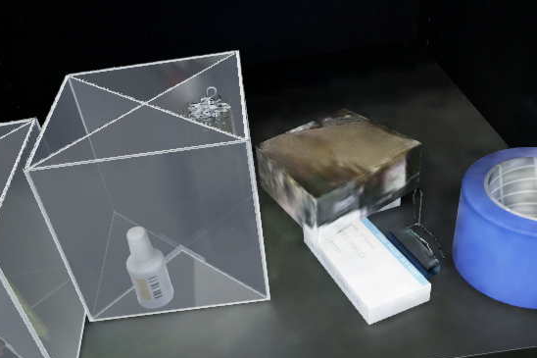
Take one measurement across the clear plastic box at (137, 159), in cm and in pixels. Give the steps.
Real size ≈ 21.4 cm
Endpoints: (125, 65), (157, 313)
Size in the image = √((157 - 125)² + (313 - 65)²) = 250 px
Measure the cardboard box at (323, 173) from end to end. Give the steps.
Real size ≈ 12.4 cm
Endpoints: (276, 201), (396, 132)
Size in the image = √((396 - 276)² + (201 - 132)²) = 138 px
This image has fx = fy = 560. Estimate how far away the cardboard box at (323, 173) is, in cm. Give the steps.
Distance from the camera = focal length × real size / size in the image = 560 × 12.4 / 138 = 50.3 cm
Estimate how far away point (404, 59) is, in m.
0.77
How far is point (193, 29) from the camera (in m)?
0.79
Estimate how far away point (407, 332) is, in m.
0.42
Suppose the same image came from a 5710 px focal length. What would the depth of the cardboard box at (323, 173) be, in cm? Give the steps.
Distance from the camera = focal length × real size / size in the image = 5710 × 12.4 / 138 = 513.1 cm
